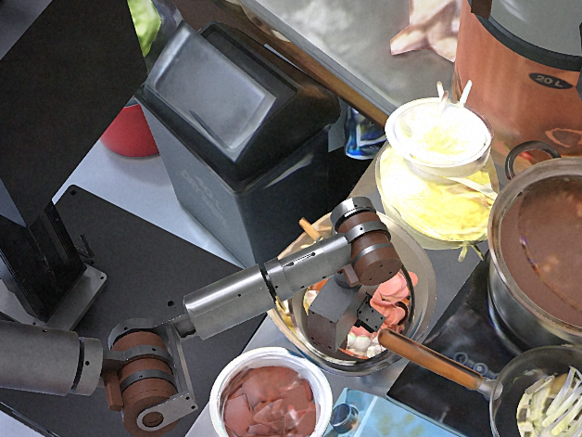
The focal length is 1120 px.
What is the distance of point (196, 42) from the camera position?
2.327 m

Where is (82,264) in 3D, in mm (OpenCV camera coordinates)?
(-412, 92, 2228)

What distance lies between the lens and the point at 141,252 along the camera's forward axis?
2.299m

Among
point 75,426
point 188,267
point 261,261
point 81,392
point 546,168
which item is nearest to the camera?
point 81,392

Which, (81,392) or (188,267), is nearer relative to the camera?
(81,392)

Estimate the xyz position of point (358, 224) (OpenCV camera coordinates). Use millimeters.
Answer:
(81, 7, 1345)

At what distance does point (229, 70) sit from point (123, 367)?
1.104 meters

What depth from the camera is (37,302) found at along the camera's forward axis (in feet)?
6.985

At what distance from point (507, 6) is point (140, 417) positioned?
0.770 metres

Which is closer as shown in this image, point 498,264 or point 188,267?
point 498,264

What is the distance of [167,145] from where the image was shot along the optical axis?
97.83 inches

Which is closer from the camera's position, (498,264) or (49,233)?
(498,264)

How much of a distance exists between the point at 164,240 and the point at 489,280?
84.8 centimetres

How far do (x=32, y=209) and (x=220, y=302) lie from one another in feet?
1.007

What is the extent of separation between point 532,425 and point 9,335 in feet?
2.381

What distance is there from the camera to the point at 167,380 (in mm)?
1275

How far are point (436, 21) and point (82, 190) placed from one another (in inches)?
33.21

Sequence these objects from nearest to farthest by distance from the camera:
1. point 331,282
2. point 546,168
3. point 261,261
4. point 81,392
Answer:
point 81,392 < point 331,282 < point 546,168 < point 261,261

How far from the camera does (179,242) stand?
2305mm

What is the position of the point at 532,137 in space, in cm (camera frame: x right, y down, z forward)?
(37.4, -12.5, 173.6)

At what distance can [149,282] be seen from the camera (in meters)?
2.263

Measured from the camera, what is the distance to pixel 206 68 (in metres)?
2.301

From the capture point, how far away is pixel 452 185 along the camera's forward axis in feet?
5.633
